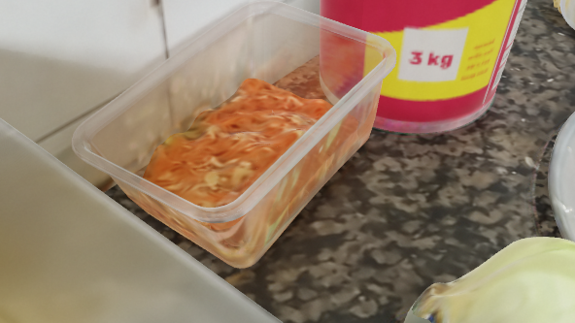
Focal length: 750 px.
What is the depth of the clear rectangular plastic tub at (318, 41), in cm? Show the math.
Real size ≈ 14.1 cm
Edges: (179, 50), (326, 182)
Apparent size = √((326 - 179)² + (182 - 50)²) = 198 px
Distance from the camera = focal length · real size / apparent size = 750 · 14.1 / 198 = 53.4 cm
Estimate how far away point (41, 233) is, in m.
0.28
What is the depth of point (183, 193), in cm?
51.8
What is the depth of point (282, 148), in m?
0.53
